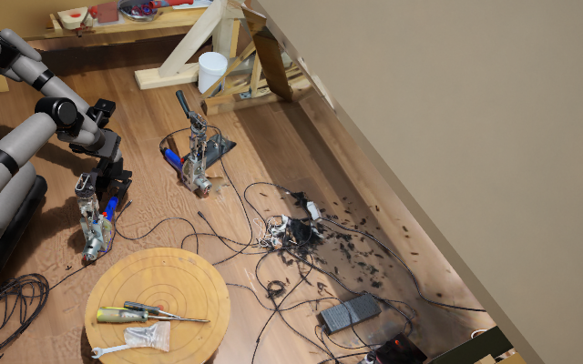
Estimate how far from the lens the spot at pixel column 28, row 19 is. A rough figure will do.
around 61 in
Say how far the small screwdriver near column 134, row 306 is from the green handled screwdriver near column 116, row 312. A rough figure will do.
around 2 in
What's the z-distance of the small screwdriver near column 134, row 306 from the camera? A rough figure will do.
around 43 in
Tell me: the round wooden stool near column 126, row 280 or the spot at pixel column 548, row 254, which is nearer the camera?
the spot at pixel column 548, row 254
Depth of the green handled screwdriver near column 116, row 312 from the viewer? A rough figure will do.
around 42 in
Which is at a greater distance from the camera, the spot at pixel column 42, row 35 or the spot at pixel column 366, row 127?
the spot at pixel column 42, row 35
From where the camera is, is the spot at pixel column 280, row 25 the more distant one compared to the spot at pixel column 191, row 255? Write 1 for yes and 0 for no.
1
